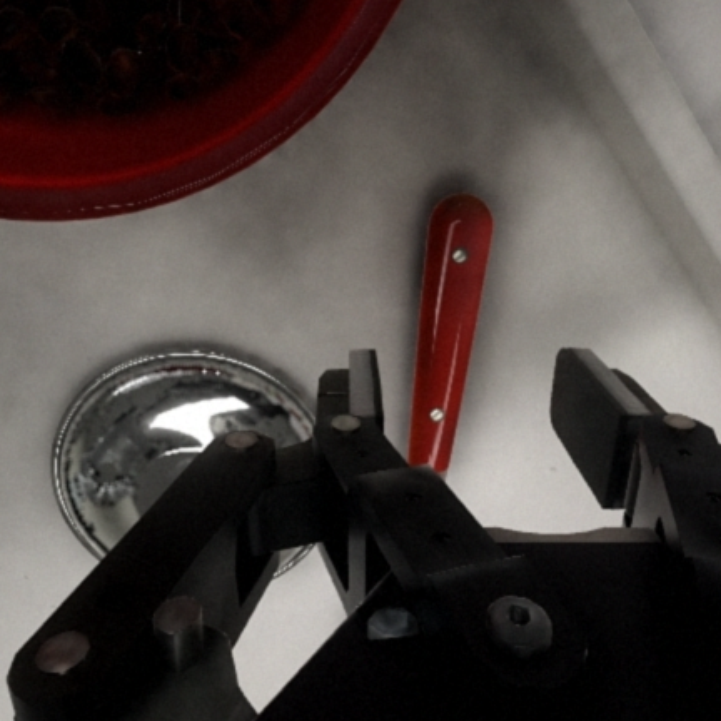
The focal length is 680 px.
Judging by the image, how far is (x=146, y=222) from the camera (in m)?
0.197

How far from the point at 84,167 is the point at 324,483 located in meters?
0.085

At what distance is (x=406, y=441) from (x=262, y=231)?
0.275 ft

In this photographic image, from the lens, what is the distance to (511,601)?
7.2 cm

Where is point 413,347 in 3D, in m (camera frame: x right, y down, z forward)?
(0.017, -0.004, 0.217)

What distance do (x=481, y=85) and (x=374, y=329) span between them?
77 millimetres

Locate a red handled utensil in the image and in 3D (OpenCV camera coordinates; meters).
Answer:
(448, 324), at (0.026, -0.011, 0.202)

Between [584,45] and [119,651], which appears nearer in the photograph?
[119,651]

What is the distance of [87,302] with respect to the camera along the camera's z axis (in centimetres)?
20.5

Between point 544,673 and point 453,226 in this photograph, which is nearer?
point 544,673

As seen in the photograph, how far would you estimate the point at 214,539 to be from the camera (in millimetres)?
97

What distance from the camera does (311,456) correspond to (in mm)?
124

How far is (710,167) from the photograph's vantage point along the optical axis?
0.177m

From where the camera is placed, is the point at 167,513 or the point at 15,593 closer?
the point at 167,513

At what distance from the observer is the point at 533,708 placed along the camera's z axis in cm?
6.6

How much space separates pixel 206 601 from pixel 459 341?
0.125 meters

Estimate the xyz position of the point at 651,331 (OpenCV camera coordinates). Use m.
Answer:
(0.092, -0.009, 0.220)

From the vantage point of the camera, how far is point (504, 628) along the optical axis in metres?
0.069
